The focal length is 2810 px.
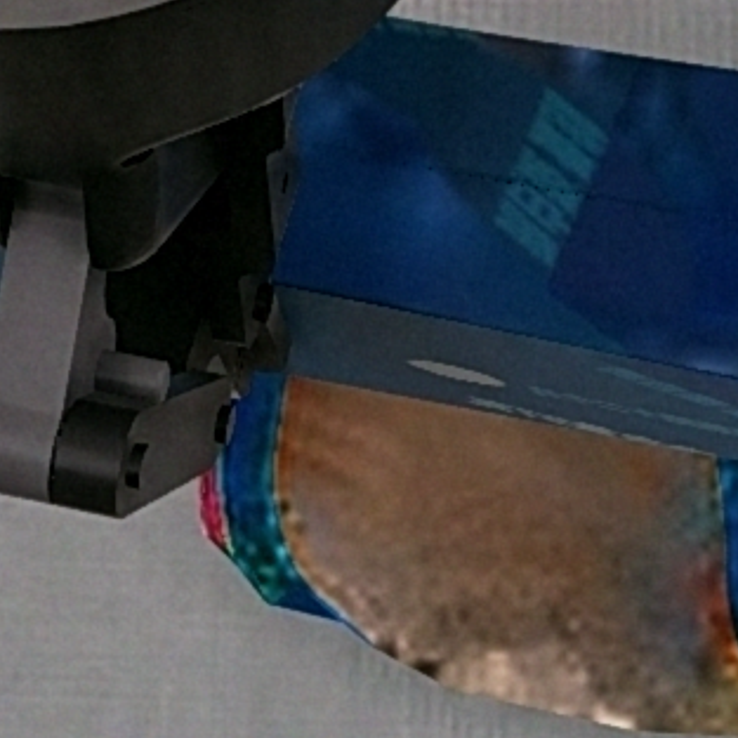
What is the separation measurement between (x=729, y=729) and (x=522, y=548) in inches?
1.94

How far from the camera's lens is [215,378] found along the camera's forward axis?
342mm

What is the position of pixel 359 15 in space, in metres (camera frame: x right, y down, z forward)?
(-0.001, -0.034, 0.269)

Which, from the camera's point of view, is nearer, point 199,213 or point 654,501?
point 199,213

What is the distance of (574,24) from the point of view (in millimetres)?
538

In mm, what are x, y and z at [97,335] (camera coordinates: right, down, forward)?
(-30, -4, 306)

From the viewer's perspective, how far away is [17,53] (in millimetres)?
251

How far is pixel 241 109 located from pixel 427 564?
206 millimetres

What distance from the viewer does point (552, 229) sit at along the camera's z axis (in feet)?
1.208

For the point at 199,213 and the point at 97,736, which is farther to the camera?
the point at 97,736

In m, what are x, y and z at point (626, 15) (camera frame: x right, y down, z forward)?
(0.049, -0.068, 0.539)

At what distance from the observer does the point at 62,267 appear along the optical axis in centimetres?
29.6

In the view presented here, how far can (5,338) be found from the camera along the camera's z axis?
0.297 metres

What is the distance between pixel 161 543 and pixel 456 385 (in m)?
0.124

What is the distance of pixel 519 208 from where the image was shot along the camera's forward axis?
0.369 m

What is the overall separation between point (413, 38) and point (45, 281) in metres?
0.096

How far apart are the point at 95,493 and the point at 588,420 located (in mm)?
125

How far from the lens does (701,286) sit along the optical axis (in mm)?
365

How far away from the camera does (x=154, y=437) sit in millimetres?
310

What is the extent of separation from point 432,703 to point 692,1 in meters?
0.145
